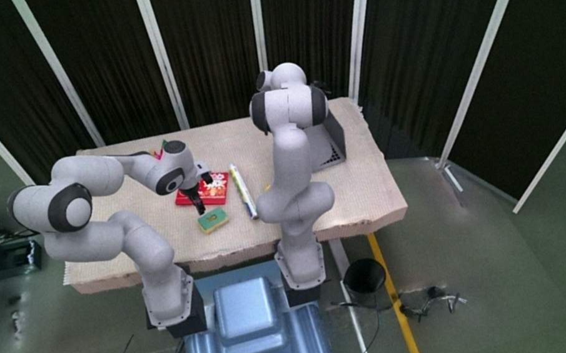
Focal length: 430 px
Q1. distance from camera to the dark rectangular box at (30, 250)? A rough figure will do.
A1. 2.5 m

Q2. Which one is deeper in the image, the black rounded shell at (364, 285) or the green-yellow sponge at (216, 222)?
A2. the black rounded shell

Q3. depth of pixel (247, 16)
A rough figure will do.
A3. 2.1 m

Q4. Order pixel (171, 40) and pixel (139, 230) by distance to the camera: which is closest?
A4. pixel (139, 230)

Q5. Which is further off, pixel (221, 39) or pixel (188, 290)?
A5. pixel (221, 39)

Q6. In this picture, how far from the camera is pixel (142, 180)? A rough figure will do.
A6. 1.4 m

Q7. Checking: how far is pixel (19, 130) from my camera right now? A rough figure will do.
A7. 1.9 m

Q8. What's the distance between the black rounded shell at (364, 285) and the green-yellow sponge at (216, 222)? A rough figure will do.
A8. 1.0 m

